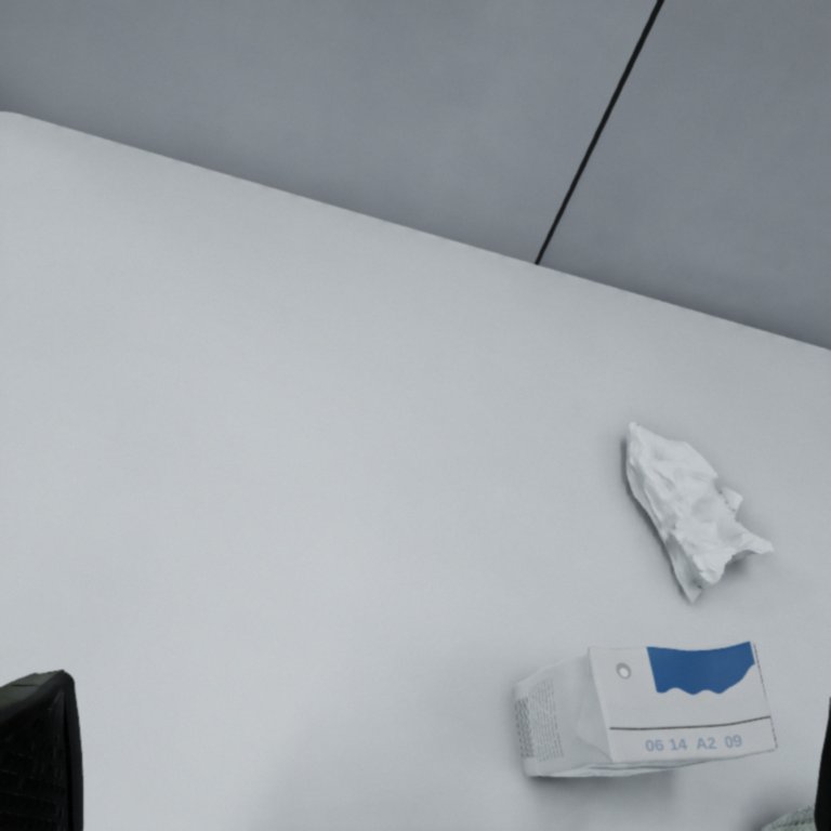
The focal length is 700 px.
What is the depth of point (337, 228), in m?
0.460
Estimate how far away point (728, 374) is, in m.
0.448
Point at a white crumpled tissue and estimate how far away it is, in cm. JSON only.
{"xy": [653, 466], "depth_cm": 37.9}
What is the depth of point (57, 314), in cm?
40.3
